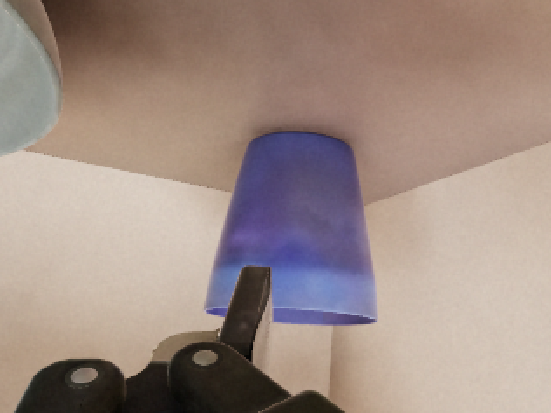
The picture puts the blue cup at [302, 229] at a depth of 28.0 cm.
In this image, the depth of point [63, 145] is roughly 35.7 cm.
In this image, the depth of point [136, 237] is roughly 38.8 cm.
